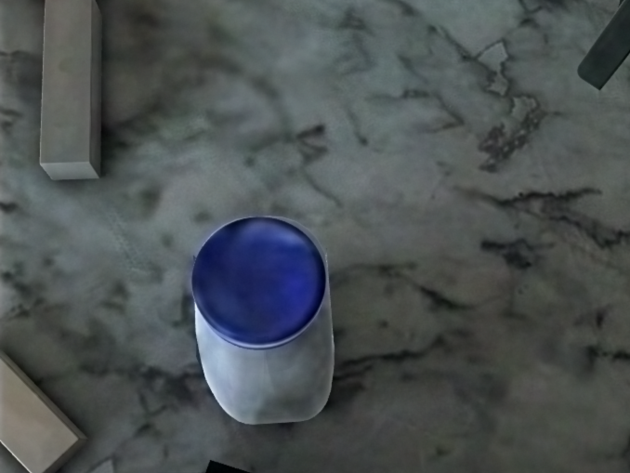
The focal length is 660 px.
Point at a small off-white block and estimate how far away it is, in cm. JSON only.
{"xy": [27, 439], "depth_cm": 28.6}
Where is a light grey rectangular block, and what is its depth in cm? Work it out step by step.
Pixel: (61, 51)
Edge pixels: (42, 86), (101, 87)
Span in the image = sqrt((101 - 42)^2 + (87 - 86)^2) = 59 px
True span: about 2.8 cm
Depth = focal length * true span / span in the image = 660 * 2.8 / 59 = 31.3 cm
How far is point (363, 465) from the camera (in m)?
0.312
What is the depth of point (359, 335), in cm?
32.6
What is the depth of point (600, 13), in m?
0.385
